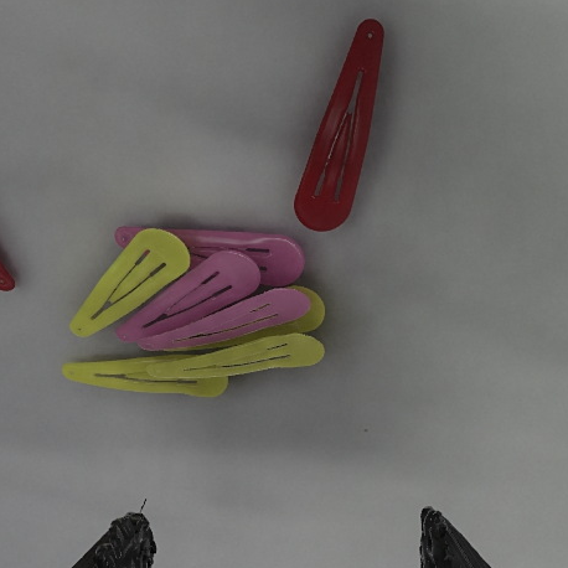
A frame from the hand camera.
Which of the yellow hair clip near x=299, y=347 or the red hair clip near x=361, y=60 is nearest the gripper's fingertips?
A: the yellow hair clip B: the red hair clip
A: the yellow hair clip
lateral offset of the spot at pixel x=552, y=199 from the gripper fingers?
A: left by 2.4 inches B: right by 2.4 inches
B: right by 2.4 inches
What's the fingertip-to-target distance if the target is the pink hair clip near x=289, y=308?
A: 3.9 inches B: 0.9 inches C: 1.9 inches
C: 1.9 inches
How far away along the pointing direction is the spot at pixel x=552, y=199 from the gripper fingertips?
A: 7.4 inches B: 1.6 inches C: 0.8 inches D: 3.5 inches
B: 1.6 inches
What vertical offset, in the gripper frame, lies between the spot at pixel x=552, y=199 and the gripper's approach axis?
A: up by 2.3 inches B: down by 2.3 inches
A: up by 2.3 inches
Distance and direction, both horizontal and vertical, from the gripper's aim to the spot at pixel x=277, y=304?
A: left by 0.1 inches and down by 1.4 inches B: left by 0.1 inches and up by 1.4 inches
B: left by 0.1 inches and up by 1.4 inches
